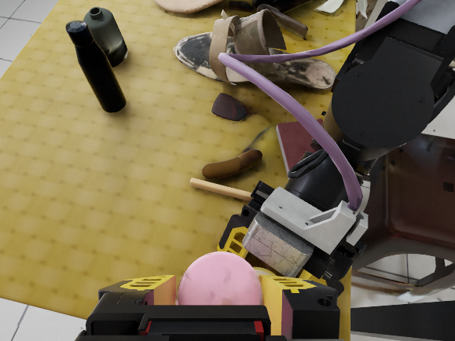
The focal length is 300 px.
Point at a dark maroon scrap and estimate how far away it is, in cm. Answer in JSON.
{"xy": [236, 110], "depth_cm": 38.9}
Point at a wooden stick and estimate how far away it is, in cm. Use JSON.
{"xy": [215, 187], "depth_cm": 33.1}
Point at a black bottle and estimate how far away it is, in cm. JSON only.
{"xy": [99, 75], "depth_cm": 34.2}
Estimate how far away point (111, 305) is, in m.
0.118
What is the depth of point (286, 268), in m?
0.188
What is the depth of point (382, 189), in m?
0.659
